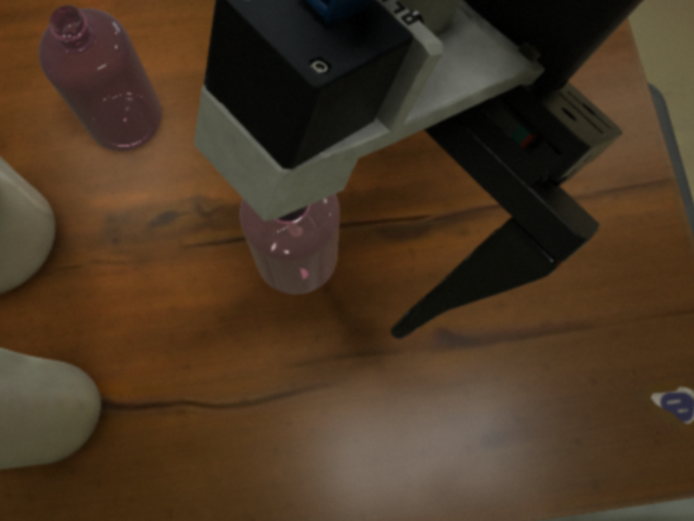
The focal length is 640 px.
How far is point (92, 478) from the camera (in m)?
0.472
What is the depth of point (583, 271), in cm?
49.0
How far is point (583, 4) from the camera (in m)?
0.171
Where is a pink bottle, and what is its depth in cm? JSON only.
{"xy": [96, 61], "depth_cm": 43.3}
